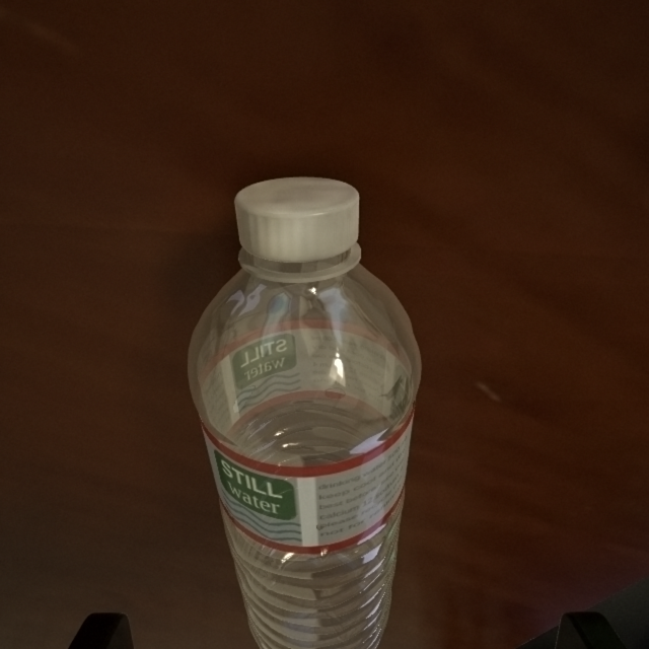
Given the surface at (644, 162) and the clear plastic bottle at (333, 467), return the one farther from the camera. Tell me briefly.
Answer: The surface at (644, 162) is more distant.
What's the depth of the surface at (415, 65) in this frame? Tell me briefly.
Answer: Close to 11.2 centimeters.
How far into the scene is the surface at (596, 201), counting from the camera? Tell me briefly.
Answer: Depth: 13.2 centimeters.
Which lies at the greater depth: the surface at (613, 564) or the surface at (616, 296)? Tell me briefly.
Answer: That would be the surface at (613, 564).
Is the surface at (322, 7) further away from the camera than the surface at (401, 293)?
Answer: no
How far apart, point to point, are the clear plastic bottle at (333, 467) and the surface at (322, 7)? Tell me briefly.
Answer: I'd say 11.1 centimeters.
